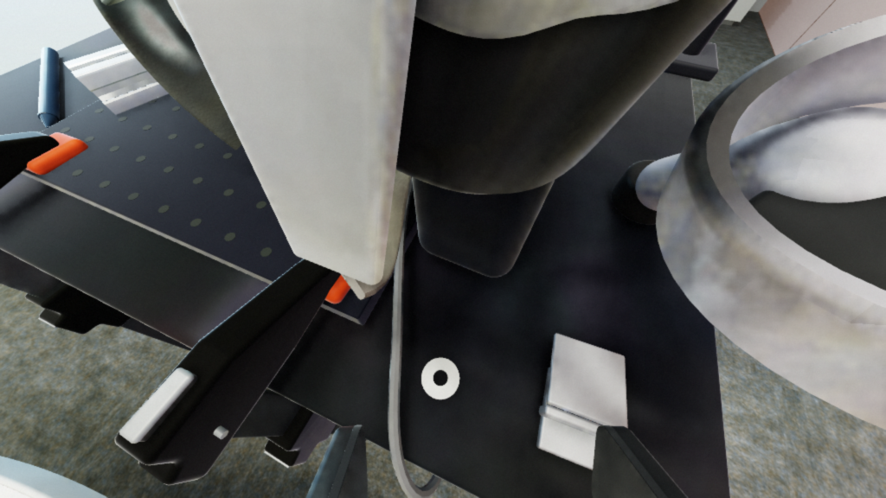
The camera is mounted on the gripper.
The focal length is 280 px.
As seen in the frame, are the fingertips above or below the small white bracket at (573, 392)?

below

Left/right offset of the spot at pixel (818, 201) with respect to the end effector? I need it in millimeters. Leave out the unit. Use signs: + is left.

-89

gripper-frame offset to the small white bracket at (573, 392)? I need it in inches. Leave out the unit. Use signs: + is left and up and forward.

[-1.8, -0.7, 1.8]

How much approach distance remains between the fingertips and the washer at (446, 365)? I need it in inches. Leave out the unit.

2.4

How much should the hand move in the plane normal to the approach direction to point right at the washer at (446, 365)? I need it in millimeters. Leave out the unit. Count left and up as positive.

[7, -16]

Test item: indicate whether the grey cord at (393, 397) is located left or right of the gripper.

left

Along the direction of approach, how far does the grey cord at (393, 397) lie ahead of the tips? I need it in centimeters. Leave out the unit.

4.6

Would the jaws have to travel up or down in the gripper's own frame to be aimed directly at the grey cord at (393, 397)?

down

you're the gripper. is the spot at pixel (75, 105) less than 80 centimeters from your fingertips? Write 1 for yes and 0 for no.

1

